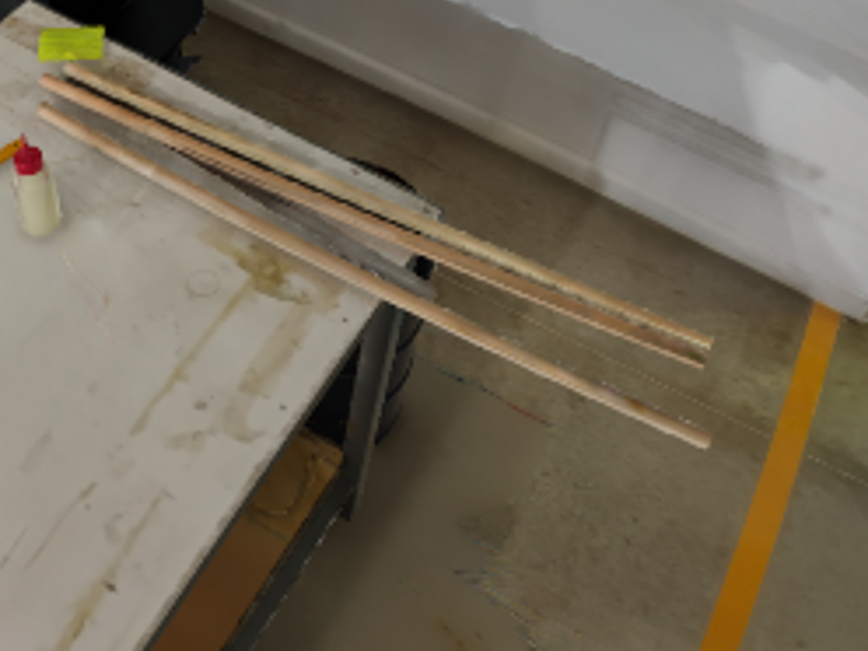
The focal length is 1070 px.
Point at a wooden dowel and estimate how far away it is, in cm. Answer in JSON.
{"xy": [442, 253], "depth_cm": 131.8}
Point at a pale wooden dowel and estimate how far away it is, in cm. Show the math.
Pixel: (306, 173)
Opposite edges: (63, 67), (710, 347)
Size in the image = √((710 - 63)² + (347 - 67)²) = 705 px
Real size ≈ 94.3 cm
Distance from the camera = focal length × real size / size in the image = 1070 × 94.3 / 705 = 143.1 cm
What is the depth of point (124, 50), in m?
1.46
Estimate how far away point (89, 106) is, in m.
1.36
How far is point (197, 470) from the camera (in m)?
1.10
